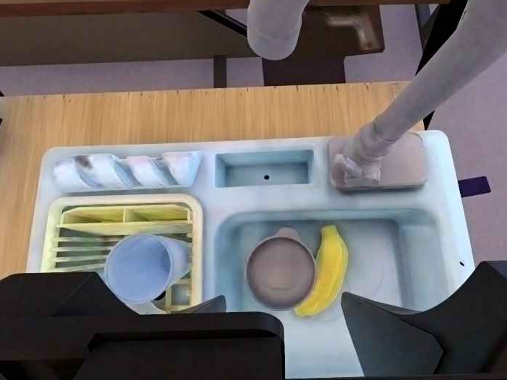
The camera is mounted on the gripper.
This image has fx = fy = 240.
**Let me know the depth of the can located at (x=290, y=264). (Unit: inches) Number only.**
8.6

**Tell me the sideways offset of the surface at (x=406, y=230) relative to the end effector. (Unit: inches) Number only. Positive means right.**
5.4

**is it lined up with the can located at (x=290, y=264) within 0.5 inches or not
Reply YES or NO.**
NO

**What's the lateral misalignment of the yellow dish rack located at (x=151, y=222) relative to the jaws? (Unit: inches) Number only. Positive means right.**
-4.4

**For pointing straight at the surface at (x=99, y=165), is the needed shift up or down in the camera frame?**
up

**how far forward along the gripper's axis is the yellow dish rack located at (x=151, y=222) relative to the finger tips
(Unit: inches) Number only.**
2.7

